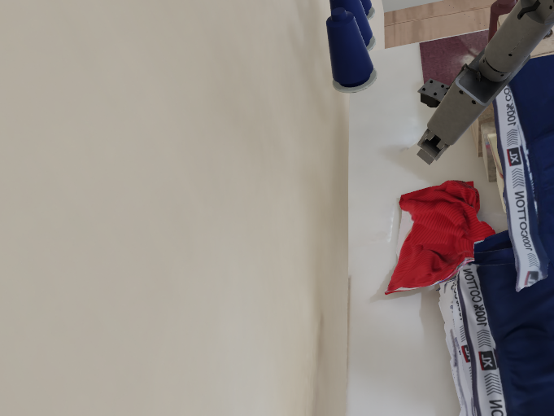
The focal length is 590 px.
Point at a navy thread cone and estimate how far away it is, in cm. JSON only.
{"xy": [348, 41], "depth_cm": 98.8}
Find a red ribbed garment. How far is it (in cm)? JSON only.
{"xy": [425, 248], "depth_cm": 92.1}
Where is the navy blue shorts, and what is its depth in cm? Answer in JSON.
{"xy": [468, 369], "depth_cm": 75.1}
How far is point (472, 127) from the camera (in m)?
1.08
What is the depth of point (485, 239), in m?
0.90
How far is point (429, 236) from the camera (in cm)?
93.0
